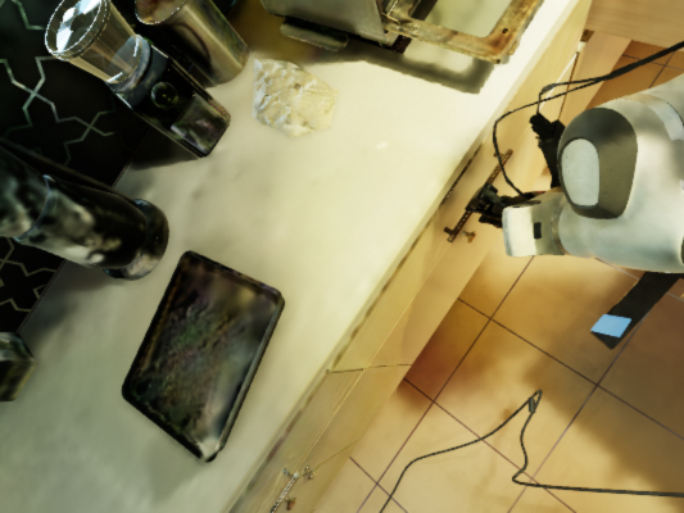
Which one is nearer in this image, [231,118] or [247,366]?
[247,366]

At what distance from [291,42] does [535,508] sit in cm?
146.4

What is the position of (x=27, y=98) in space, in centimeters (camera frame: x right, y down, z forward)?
(-54.8, -27.6, 63.7)

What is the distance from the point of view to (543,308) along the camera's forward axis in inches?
52.47

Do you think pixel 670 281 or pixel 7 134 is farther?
pixel 670 281

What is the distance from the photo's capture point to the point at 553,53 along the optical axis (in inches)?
26.55

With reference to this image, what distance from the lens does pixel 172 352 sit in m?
0.674

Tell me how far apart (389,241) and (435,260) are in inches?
9.19

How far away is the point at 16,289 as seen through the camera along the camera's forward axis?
2.563 ft

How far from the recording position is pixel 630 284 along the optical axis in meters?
1.269

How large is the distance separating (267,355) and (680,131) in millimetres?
568

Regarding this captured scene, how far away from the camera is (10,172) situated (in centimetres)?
49.9

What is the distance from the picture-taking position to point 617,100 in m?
0.386

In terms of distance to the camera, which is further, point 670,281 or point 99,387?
point 670,281

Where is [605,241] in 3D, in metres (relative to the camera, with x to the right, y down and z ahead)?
(0.275, -0.015, 0.414)

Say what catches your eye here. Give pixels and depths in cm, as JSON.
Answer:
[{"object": "black baking tray", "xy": [200, 385], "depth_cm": 63.8}, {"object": "metal container", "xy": [199, 26], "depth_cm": 66.7}, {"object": "crumpled whitish sheet", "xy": [307, 101], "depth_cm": 69.2}, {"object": "coffee grinder", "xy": [130, 77], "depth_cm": 62.7}]

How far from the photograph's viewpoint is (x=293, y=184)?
0.675 m

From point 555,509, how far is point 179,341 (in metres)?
1.238
